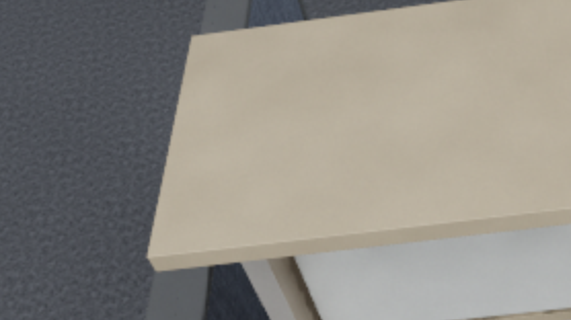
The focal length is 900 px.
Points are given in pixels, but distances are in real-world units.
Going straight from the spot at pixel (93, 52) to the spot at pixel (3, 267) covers 24 inches.
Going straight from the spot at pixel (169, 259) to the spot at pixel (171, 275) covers 15 inches.
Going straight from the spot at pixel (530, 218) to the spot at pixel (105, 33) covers 81 inches.
